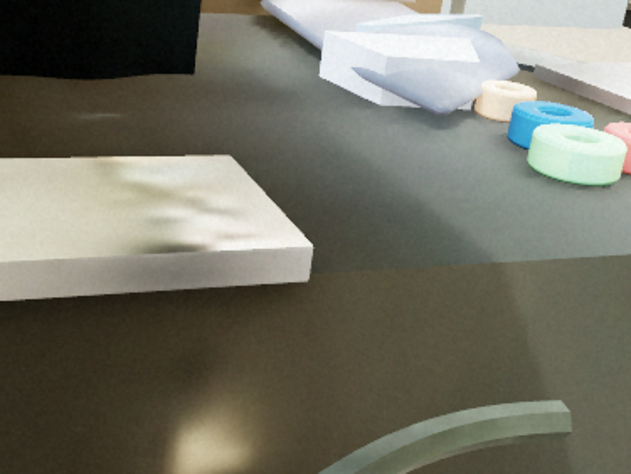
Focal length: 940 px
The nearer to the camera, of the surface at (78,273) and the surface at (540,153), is the surface at (78,273).
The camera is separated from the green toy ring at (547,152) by 38.7 cm.
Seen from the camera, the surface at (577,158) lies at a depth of 38.1 cm.
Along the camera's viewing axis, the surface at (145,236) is 25.7 cm out.
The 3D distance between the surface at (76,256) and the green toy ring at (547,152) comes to 21.8 cm.
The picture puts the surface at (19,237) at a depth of 24.6 cm.
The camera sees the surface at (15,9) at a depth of 42.8 cm.
